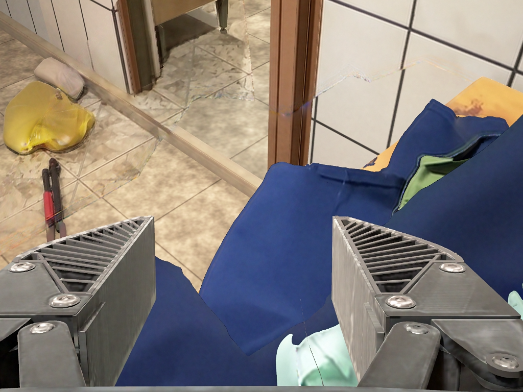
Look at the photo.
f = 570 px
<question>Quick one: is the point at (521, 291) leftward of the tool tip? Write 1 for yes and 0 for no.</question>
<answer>0</answer>
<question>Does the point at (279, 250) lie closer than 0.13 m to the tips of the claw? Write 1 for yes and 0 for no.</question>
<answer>0</answer>
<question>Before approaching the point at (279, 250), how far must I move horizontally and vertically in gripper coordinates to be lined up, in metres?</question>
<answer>right 0.020, then down 0.088</answer>
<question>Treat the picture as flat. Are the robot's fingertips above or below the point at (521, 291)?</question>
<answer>above</answer>
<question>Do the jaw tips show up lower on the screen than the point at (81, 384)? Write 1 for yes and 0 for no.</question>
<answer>0</answer>
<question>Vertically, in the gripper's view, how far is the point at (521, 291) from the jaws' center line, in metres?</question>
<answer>down 0.080</answer>
